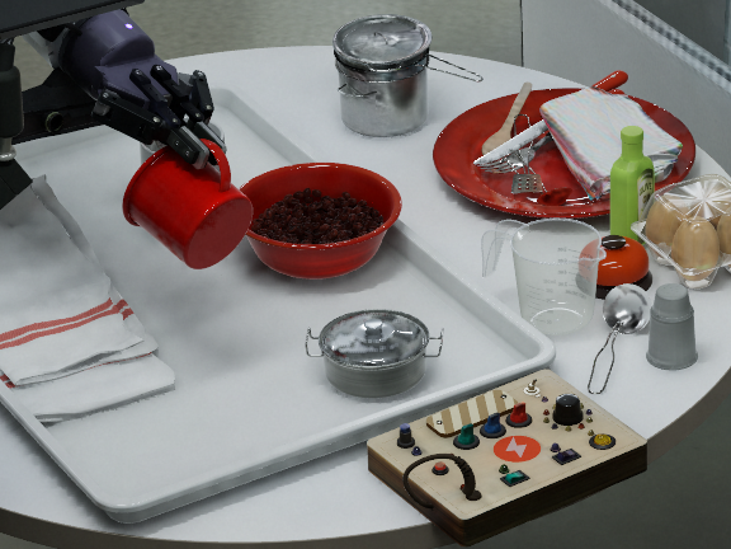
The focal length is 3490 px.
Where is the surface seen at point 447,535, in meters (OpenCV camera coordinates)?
(0.069, 0.219, 2.934)

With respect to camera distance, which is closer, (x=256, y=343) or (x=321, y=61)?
(x=256, y=343)

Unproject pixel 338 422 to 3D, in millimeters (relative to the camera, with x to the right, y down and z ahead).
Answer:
(-24, 129, 3051)

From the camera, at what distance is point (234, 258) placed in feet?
10.840

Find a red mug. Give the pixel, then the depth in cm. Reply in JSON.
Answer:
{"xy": [204, 230], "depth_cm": 304.2}

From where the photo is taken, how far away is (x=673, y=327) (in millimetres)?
3090

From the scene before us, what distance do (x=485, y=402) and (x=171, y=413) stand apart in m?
0.281

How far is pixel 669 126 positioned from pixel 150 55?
0.604 m

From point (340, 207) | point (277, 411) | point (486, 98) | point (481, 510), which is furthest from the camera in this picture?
point (486, 98)

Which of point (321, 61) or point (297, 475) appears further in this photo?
point (321, 61)

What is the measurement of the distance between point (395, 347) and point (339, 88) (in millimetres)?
477

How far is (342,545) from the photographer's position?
2.915m

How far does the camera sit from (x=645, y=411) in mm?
3054

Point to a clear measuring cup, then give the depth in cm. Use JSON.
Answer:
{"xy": [547, 258], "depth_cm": 319.7}

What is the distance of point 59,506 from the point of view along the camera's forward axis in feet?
9.741

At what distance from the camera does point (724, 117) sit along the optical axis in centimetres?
446.3

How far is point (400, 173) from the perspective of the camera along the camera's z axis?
344.2cm

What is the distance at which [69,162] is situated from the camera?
136.84 inches

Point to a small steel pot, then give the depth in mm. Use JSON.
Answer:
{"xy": [339, 376], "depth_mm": 3079}

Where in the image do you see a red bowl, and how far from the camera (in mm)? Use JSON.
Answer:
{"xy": [328, 176], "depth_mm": 3338}

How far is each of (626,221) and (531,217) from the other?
4.61 inches
